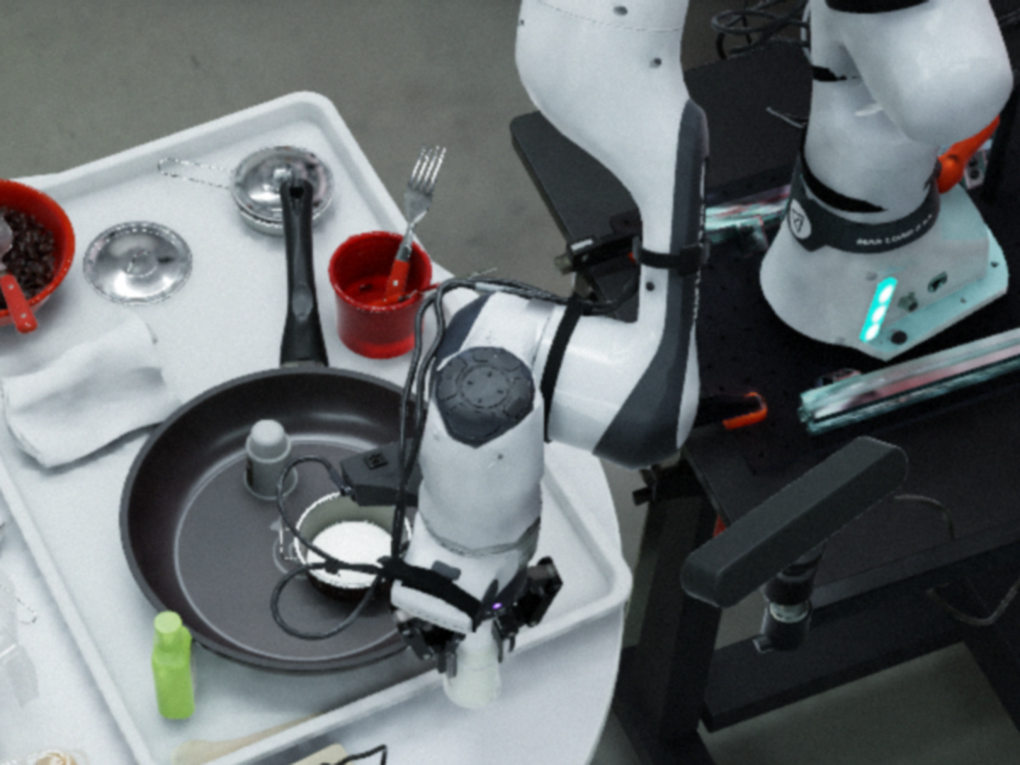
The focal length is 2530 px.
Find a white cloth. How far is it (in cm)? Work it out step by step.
Position in the image: (128, 396)
Opposite edges: (13, 440), (156, 355)
Span in pixels = √((156 − 13)² + (440 − 355)²) = 166 px
Physical span ≈ 14.3 cm
Depth = focal length × physical span ÷ span in pixels = 2530 × 14.3 ÷ 166 = 217.9 cm
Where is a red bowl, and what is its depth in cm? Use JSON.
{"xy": [9, 198], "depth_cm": 231.1}
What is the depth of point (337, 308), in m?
2.27
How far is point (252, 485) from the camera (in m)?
2.19
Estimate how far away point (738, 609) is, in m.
3.06
